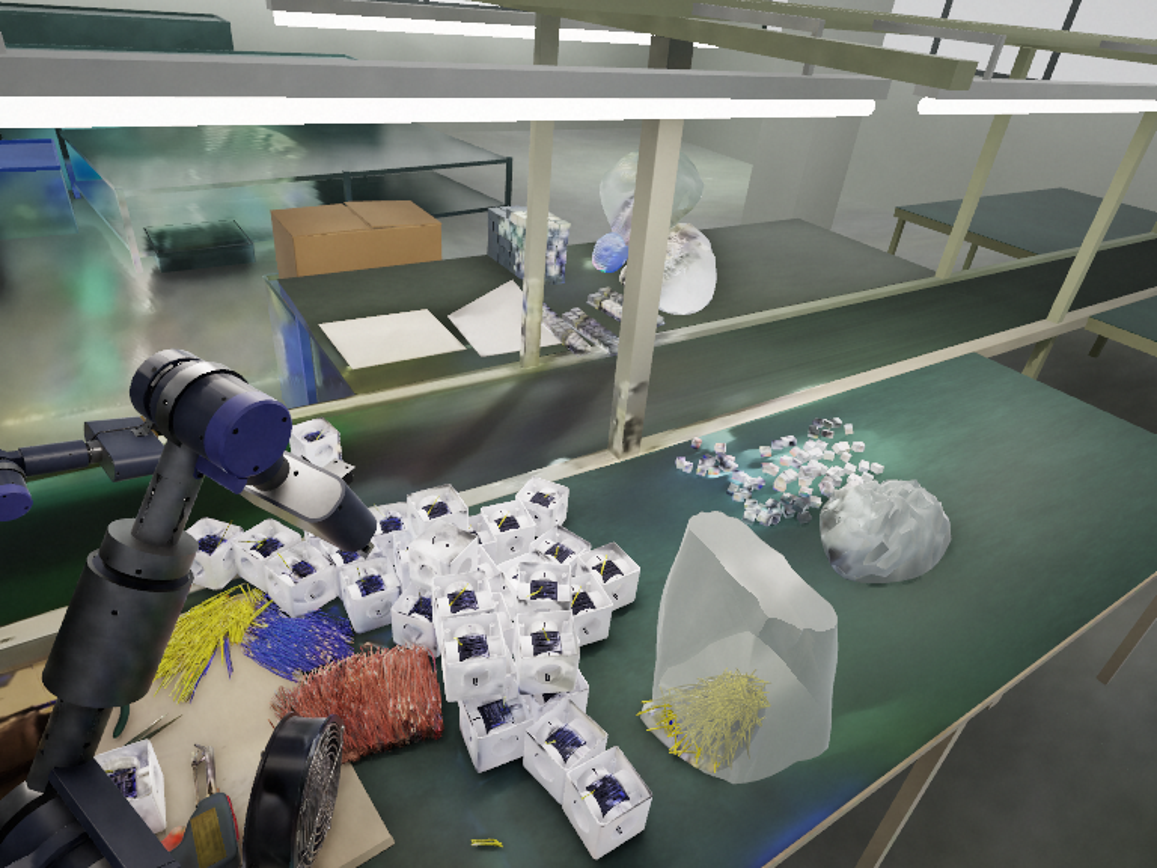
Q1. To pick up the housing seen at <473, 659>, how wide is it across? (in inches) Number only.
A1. 3.3

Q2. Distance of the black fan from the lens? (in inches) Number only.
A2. 28.9

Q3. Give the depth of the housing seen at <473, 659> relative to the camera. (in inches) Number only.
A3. 35.8

